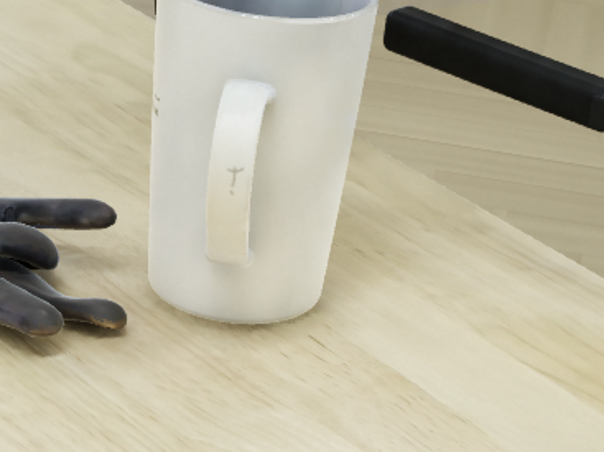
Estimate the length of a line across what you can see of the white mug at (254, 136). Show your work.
Actual size ≈ 7.6 cm
Endpoints: (151, 132), (352, 141)
Size in the image = √((352 - 151)² + (141 - 132)²) = 201 px
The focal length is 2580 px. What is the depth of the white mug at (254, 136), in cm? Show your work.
Distance = focal length × actual size / size in the image = 2580 × 7.6 / 201 = 97.6 cm
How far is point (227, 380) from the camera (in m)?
0.946
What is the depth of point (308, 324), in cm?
99.9
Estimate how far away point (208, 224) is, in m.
0.945
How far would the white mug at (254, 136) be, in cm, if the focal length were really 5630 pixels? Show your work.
Distance = focal length × actual size / size in the image = 5630 × 7.6 / 201 = 212.9 cm
